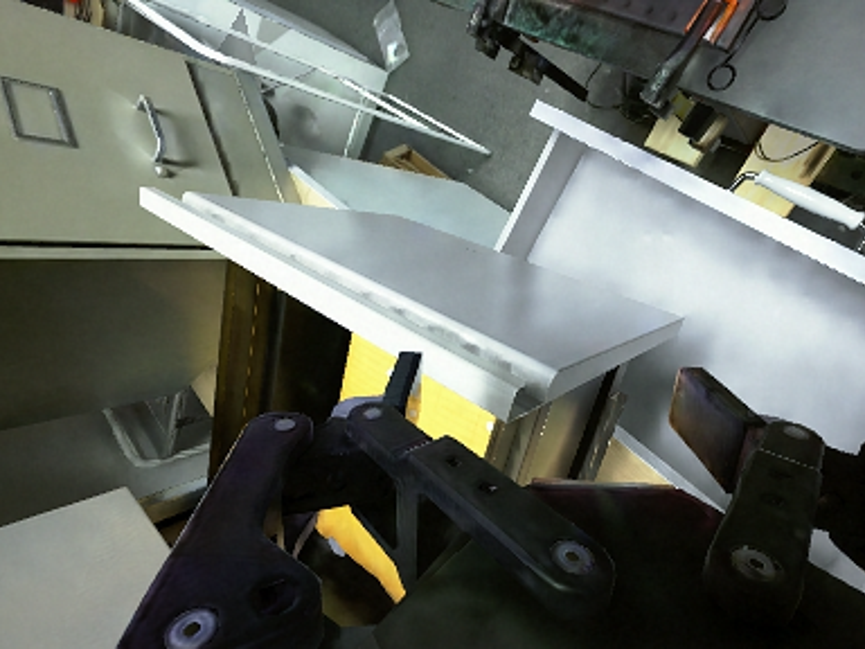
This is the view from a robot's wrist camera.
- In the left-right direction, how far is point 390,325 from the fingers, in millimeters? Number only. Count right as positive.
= -63
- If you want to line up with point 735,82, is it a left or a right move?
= right
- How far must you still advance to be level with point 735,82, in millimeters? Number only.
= 331
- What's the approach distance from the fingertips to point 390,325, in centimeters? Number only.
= 6.0
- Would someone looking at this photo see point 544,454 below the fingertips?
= yes
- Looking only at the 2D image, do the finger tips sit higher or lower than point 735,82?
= lower
